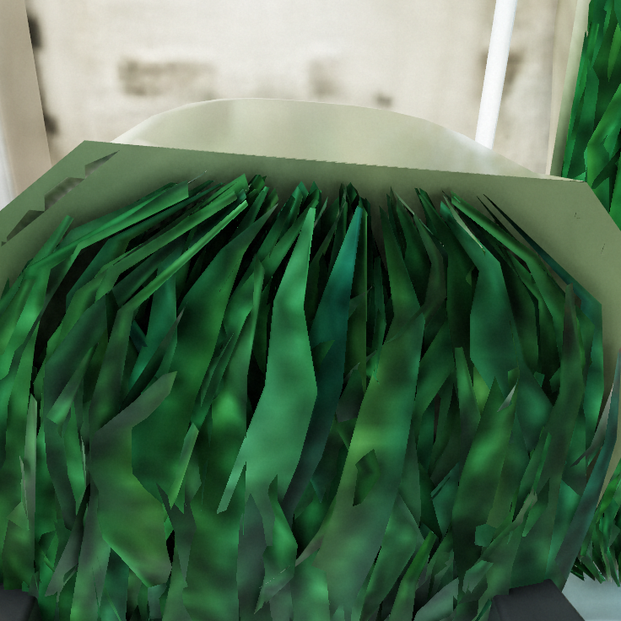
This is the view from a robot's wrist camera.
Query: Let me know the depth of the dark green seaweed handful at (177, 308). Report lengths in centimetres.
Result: 6.5 centimetres
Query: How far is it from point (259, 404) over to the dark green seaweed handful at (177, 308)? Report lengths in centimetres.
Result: 1.0 centimetres
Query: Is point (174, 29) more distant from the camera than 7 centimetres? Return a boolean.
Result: True
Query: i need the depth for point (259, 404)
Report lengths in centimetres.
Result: 6.9 centimetres
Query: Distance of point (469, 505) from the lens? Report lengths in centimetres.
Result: 7.9 centimetres
